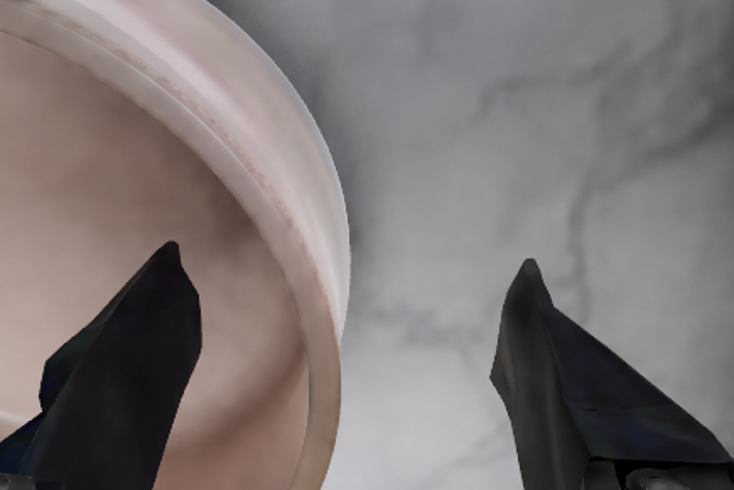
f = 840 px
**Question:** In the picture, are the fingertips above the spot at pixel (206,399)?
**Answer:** Yes.

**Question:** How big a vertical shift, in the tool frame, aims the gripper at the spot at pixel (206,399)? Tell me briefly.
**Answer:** Just 0.037 m down.

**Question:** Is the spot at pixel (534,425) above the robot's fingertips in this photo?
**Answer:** No.

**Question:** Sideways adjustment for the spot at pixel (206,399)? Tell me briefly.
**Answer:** Roughly 0.032 m left.

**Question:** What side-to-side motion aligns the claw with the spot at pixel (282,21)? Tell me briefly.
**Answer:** Best guess: 0.013 m left.

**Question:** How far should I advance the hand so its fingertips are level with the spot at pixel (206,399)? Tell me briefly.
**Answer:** 0.027 m from the fingertips.

